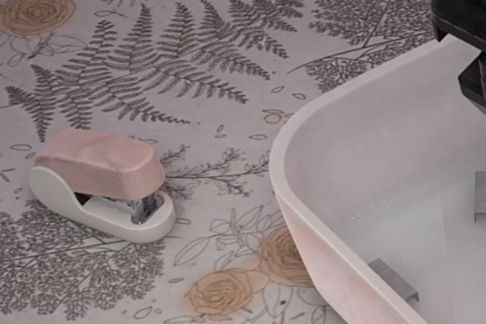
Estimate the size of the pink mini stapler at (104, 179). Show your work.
Actual span ≈ 6.3 cm
Endpoints: (37, 154), (173, 206)
Apparent span = √((173 - 37)² + (206 - 154)²) = 146 px
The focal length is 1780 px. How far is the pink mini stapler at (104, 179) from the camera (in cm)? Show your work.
Distance = focal length × actual span / apparent span = 1780 × 6.3 / 146 = 76.8 cm
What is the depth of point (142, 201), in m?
0.773
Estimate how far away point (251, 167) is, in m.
0.804
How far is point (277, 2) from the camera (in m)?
0.892
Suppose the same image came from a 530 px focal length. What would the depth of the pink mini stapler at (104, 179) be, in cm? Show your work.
Distance = focal length × actual span / apparent span = 530 × 6.3 / 146 = 22.9 cm
